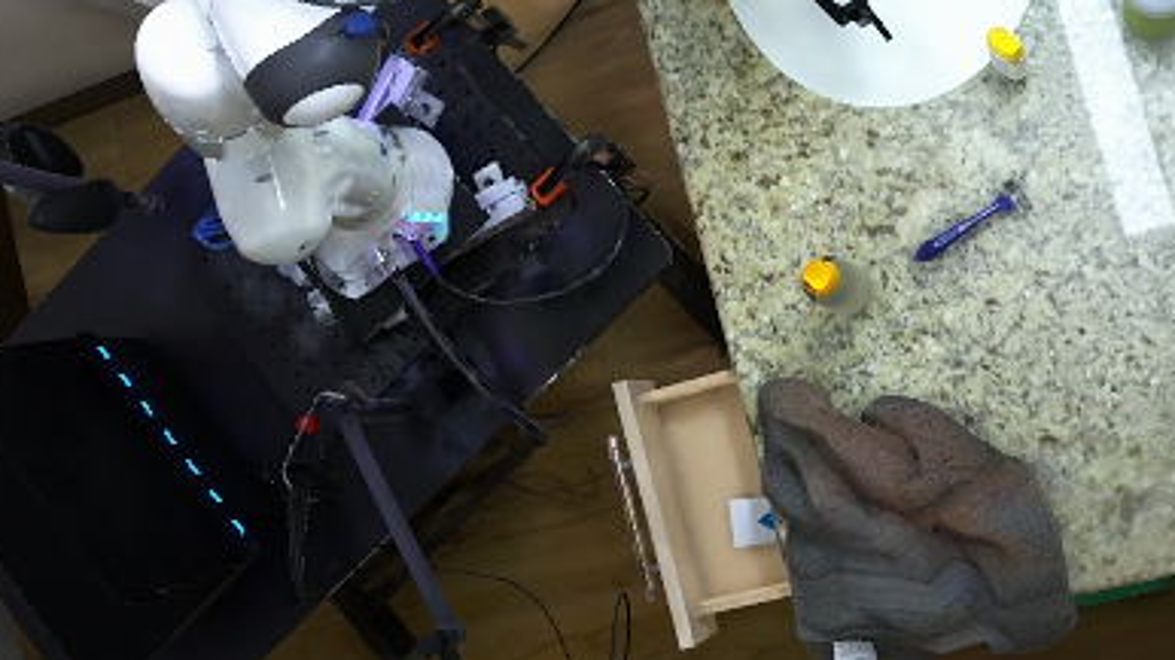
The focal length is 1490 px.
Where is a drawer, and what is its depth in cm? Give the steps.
Pixel: (680, 421)
Opposite edges: (665, 386), (723, 610)
Span in the image = √((723 − 665)² + (610 − 386)²) = 231 px
True span ≈ 26.3 cm
Depth = focal length × true span / span in the image = 1490 × 26.3 / 231 = 169.6 cm
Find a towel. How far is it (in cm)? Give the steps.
Pixel: (972, 533)
Opposite edges: (788, 548), (1040, 486)
Span in the image = √((1040 − 788)² + (548 − 486)²) = 260 px
True span ≈ 26.4 cm
Depth = focal length × true span / span in the image = 1490 × 26.4 / 260 = 151.3 cm
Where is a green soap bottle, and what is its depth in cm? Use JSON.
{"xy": [1146, 4], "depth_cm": 136.8}
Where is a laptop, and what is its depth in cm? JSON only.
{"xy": [135, 497], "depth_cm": 172.8}
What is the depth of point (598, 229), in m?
1.786
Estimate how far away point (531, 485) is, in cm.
257.3
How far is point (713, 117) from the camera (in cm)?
162.3
